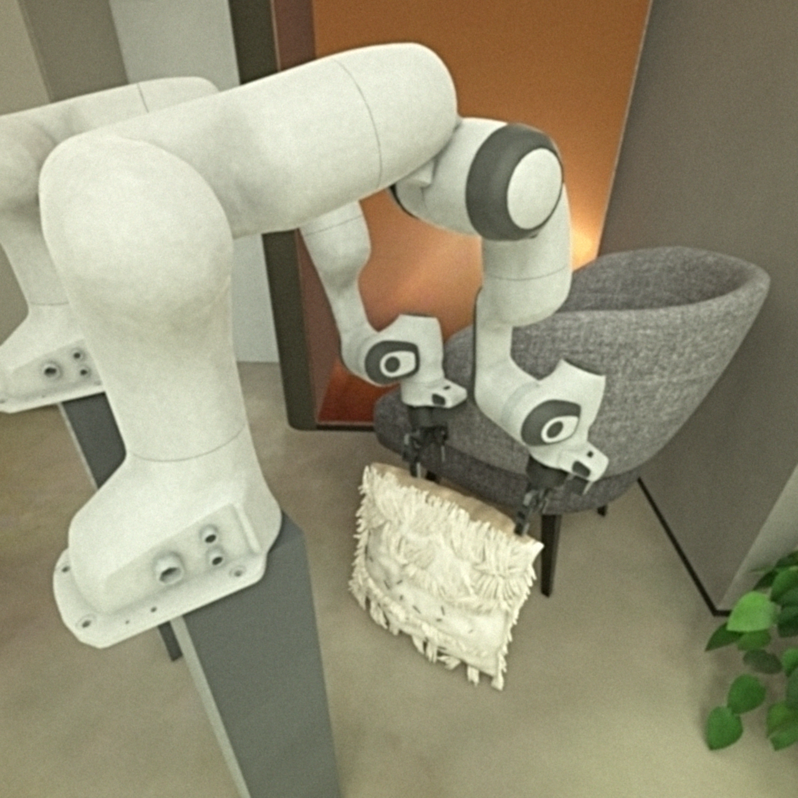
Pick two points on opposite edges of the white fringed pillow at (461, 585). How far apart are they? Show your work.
Actual size: about 41.4 cm
Opposite edges: (359, 543), (518, 609)
Size in pixels = sqrt((518 - 359)^2 + (609 - 543)^2) = 172 px
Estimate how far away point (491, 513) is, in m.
1.034
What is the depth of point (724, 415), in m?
1.248
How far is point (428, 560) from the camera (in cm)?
103.7
